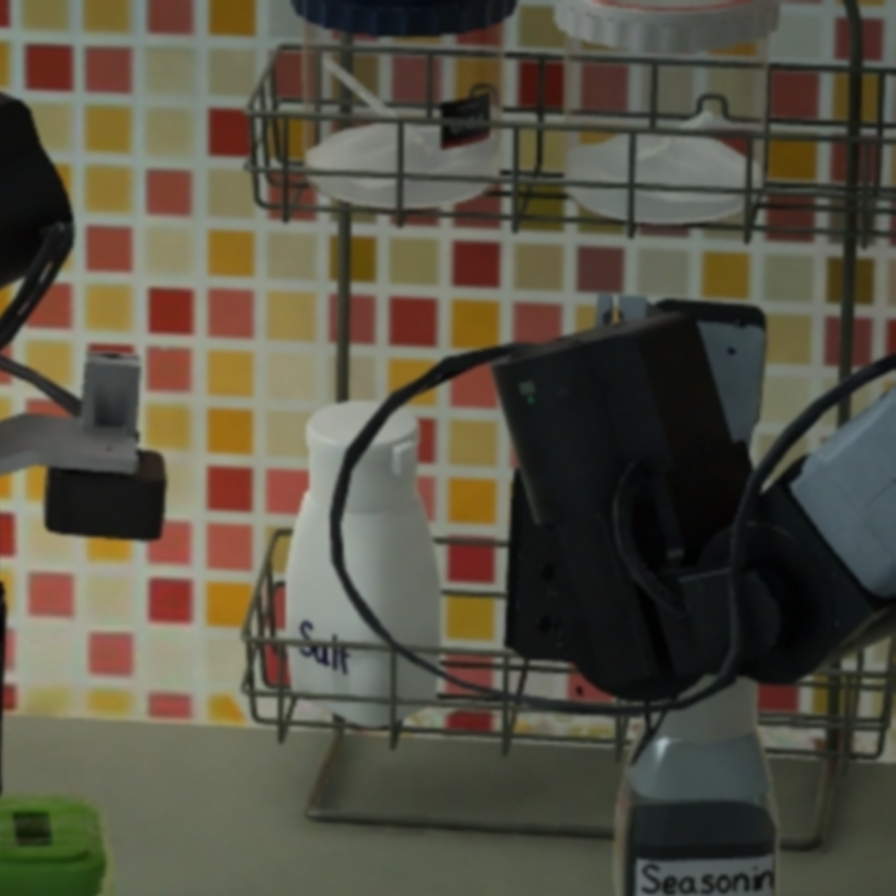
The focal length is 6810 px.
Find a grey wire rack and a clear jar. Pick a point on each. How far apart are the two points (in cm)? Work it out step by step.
Grey wire rack: pixel (530, 192), depth ≈ 265.8 cm
Clear jar: pixel (732, 74), depth ≈ 260.0 cm
Difference in the image plane ≈ 8.4 cm
Depth difference = 265.8 - 260.0 = 5.8 cm
Total distance = √(difference in the image plane² + depth difference²) = √(8.4² + 5.8²) = 10.2 cm
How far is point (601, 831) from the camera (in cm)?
269.1
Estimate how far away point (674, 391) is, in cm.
232.8
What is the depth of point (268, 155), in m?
2.672
